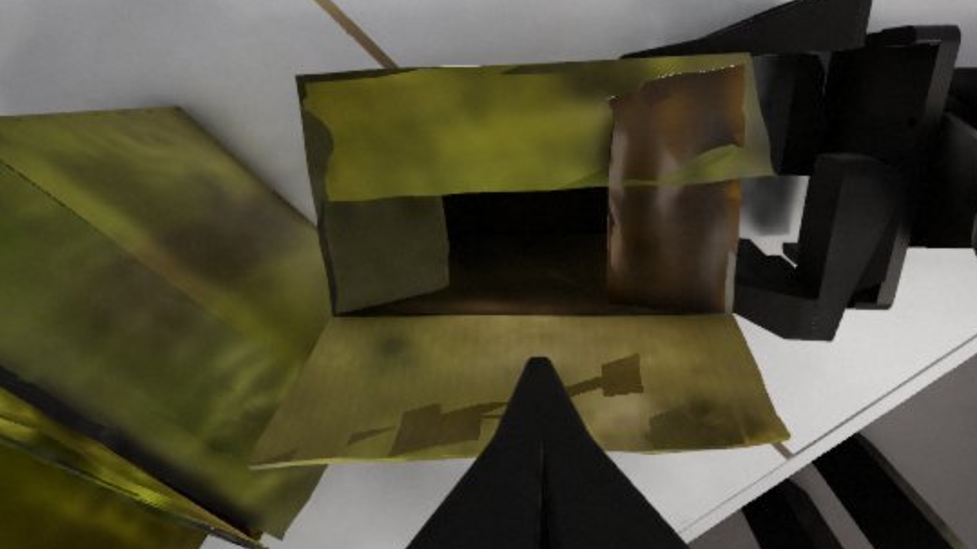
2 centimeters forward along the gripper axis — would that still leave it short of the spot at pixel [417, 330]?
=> Yes
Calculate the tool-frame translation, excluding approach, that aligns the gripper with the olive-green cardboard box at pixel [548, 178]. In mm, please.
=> 3 millimeters to the right; 29 millimeters up
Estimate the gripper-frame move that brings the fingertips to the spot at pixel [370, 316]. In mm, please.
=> 55 millimeters to the left; 17 millimeters down; 44 millimeters forward
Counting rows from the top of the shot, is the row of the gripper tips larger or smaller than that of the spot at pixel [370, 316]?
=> Larger
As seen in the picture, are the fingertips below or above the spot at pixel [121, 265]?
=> Below
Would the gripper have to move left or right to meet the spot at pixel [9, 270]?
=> Left
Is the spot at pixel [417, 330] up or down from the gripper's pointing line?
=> Down
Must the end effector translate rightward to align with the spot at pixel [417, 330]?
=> No
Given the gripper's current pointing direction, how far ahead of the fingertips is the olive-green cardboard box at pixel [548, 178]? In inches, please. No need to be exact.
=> 2 inches
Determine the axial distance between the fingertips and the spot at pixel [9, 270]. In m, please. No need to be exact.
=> 0.04 meters
